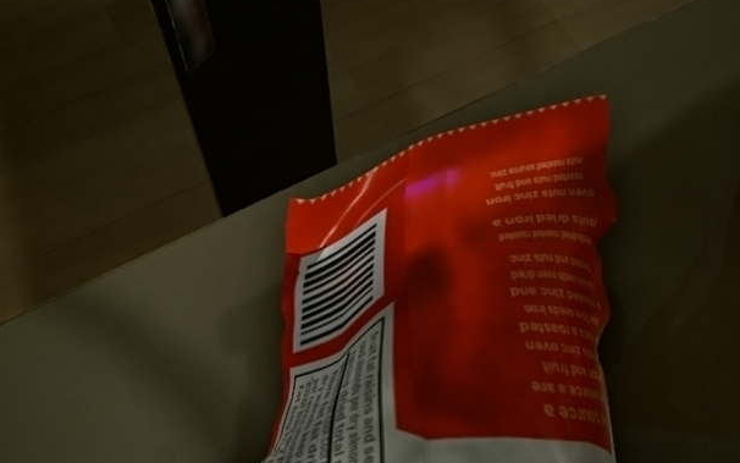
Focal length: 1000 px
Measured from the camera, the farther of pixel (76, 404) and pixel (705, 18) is pixel (705, 18).
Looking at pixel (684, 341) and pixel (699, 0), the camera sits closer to pixel (684, 341).
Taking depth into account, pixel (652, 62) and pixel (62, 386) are 12.8 cm apart.
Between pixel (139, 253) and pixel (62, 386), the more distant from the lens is pixel (139, 253).
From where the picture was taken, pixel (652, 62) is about 19.9 cm away.
